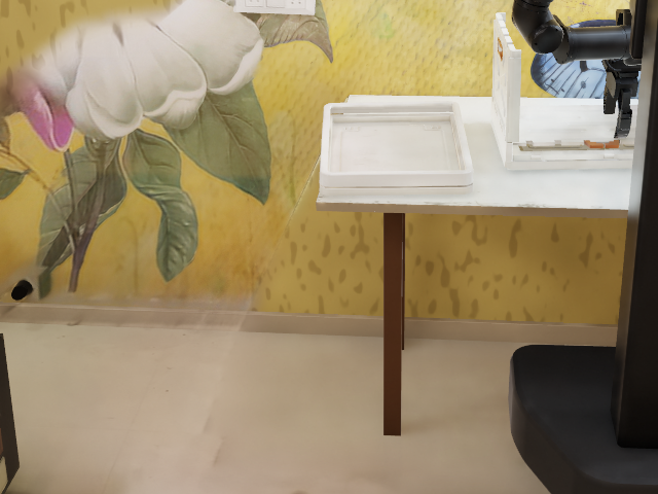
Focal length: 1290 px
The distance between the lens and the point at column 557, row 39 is 273 cm.
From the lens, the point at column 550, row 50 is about 275 cm away.
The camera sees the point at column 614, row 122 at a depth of 319 cm.
